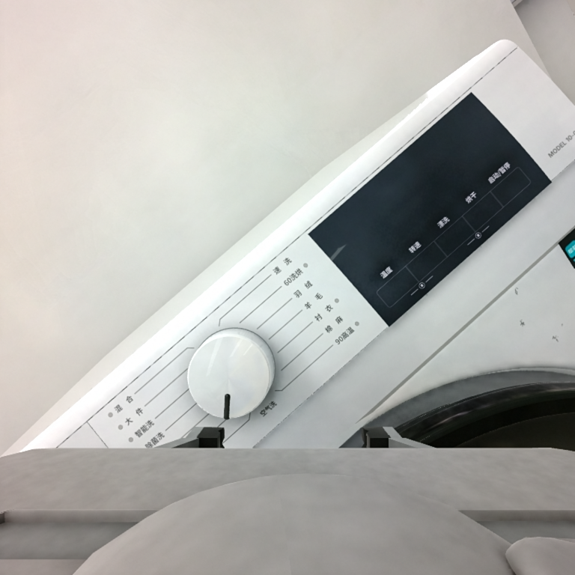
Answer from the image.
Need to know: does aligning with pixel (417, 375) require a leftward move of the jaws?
No.
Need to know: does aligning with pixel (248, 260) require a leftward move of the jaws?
Yes.
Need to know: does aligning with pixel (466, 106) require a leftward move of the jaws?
No.
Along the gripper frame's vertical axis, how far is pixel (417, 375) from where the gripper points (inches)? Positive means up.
+0.8
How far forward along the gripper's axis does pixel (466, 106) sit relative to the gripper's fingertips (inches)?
2.0
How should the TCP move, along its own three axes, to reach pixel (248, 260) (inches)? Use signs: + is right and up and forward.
-1.2, +3.9, +2.3
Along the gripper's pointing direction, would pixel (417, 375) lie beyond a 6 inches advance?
No.
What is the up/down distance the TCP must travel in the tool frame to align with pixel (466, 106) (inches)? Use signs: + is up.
+8.2
